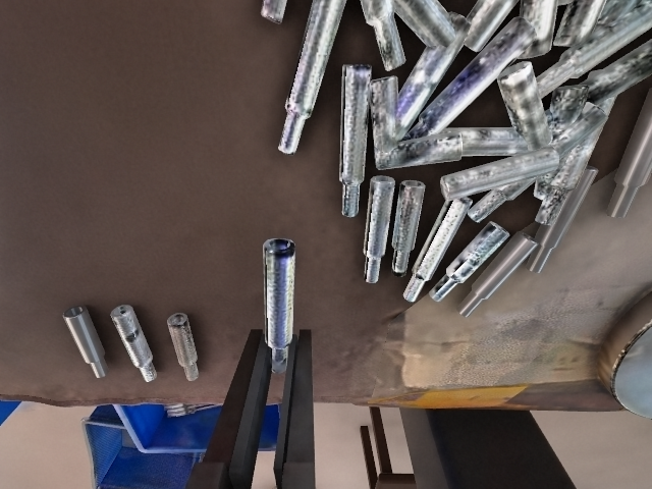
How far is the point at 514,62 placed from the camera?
0.313 ft

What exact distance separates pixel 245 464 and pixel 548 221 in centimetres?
12.1

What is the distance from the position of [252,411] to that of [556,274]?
0.142 meters

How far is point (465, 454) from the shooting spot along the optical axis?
38.6 cm

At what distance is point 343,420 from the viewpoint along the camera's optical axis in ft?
3.829

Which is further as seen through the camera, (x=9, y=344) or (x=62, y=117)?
(x=9, y=344)

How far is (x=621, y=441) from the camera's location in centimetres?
125.8

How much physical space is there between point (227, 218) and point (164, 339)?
83mm

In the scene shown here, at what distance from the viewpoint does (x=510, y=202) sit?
11.9cm

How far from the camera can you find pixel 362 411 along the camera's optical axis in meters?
1.137

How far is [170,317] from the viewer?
5.69 inches

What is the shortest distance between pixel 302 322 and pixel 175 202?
8.1cm

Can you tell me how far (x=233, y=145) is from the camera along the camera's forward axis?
0.354 feet

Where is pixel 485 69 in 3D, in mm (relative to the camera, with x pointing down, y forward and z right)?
(-51, 87, 47)

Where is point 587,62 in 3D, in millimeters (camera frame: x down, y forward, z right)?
(-52, 85, 75)

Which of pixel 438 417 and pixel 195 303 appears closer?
pixel 195 303

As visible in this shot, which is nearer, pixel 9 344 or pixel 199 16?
pixel 199 16
